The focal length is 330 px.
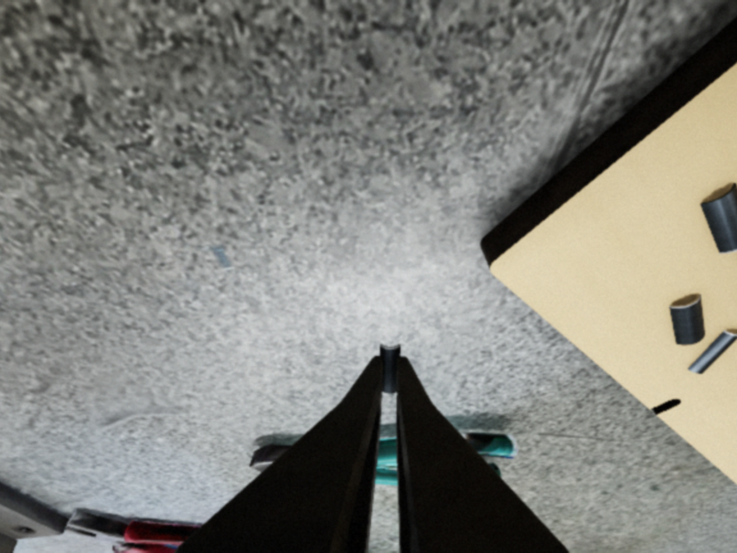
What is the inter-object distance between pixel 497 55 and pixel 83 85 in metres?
0.12

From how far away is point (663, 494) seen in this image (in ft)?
0.77

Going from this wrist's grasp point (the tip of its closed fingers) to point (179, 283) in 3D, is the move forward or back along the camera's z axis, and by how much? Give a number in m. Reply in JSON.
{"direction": "forward", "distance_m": 0.036}

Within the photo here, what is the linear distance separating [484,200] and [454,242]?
20mm

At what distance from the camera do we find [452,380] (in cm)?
17.4

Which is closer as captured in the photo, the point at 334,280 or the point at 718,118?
the point at 718,118

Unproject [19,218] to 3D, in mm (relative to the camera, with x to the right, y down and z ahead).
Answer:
(-129, -22, 140)

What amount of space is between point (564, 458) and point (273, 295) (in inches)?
8.89

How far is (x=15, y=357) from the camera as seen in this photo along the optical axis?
0.617ft

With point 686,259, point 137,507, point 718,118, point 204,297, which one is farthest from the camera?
point 137,507

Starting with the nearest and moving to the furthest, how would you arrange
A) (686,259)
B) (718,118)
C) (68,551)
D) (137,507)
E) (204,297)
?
1. (718,118)
2. (686,259)
3. (204,297)
4. (137,507)
5. (68,551)

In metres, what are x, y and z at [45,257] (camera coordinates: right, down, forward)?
(-0.129, -0.007, 0.149)

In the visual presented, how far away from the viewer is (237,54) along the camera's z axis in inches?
3.93

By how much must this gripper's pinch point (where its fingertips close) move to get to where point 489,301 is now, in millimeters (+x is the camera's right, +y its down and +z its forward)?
(47, -22, 26)

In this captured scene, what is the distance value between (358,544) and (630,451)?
0.23 meters

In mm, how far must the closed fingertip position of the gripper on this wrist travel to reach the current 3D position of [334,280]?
47

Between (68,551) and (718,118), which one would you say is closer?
(718,118)

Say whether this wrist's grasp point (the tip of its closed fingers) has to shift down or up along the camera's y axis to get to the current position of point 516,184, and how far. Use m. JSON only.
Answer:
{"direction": "up", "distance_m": 0.066}

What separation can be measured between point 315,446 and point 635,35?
5.26 inches

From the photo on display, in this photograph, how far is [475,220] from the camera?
0.395 ft

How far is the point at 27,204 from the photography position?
13.6 centimetres

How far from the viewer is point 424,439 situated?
6.3 cm

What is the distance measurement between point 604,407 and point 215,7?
0.25 metres

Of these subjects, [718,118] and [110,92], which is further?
[110,92]

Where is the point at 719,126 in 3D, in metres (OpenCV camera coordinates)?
(0.097, -0.041, 0.078)

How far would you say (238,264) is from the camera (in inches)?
5.60

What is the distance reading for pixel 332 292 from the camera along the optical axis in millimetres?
146
